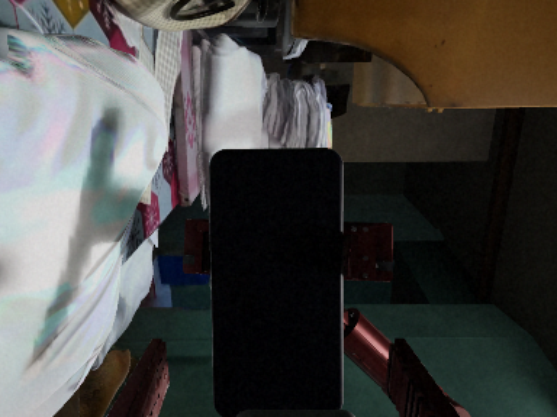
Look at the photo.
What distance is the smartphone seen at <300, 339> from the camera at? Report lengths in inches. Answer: 7.6
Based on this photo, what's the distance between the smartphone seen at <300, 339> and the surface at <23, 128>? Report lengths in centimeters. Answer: 17.1
